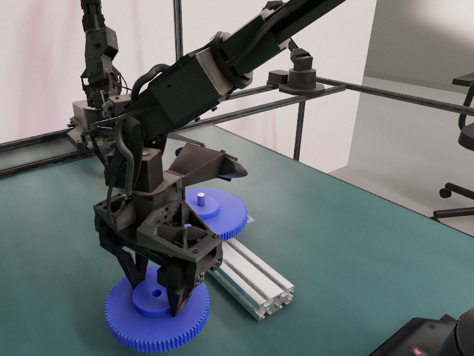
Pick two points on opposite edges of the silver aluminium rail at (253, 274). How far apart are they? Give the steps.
True size ≈ 6.6 cm
Endpoints: (235, 298), (264, 262)
Size in the image = √((264 - 235)² + (298 - 262)²) = 46 px
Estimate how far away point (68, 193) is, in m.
0.791
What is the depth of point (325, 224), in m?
0.656
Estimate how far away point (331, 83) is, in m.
1.515
